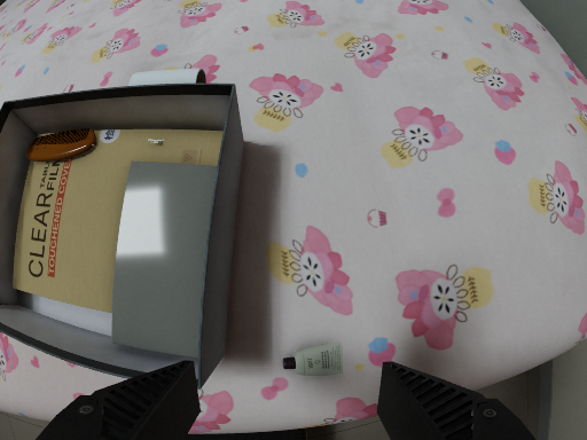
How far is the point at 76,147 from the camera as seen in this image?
0.25 metres

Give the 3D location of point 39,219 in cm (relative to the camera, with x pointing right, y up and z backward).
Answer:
(-30.0, 0.1, -23.7)

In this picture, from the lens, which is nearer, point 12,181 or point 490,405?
point 490,405

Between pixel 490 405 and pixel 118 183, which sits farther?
pixel 118 183

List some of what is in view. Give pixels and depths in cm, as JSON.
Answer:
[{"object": "brown wooden comb", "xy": [86, 140], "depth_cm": 25.3}, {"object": "small pale green tube", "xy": [330, 360], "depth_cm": 25.9}]

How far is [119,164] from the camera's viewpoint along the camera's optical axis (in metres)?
0.26

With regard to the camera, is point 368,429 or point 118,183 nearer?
point 118,183

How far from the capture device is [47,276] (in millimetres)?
229

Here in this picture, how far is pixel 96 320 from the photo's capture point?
25.3cm

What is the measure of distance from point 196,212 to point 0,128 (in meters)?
0.28

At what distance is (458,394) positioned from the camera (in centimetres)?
7.0

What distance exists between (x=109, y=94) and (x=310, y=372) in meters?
0.34

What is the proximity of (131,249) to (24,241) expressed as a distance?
0.569 ft

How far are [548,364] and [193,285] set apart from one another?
146.0cm

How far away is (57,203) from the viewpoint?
244 mm

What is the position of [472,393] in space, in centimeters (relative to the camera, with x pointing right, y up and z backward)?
(6.0, -5.9, -6.9)

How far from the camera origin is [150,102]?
9.17 inches

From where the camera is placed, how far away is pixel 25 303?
0.24 meters
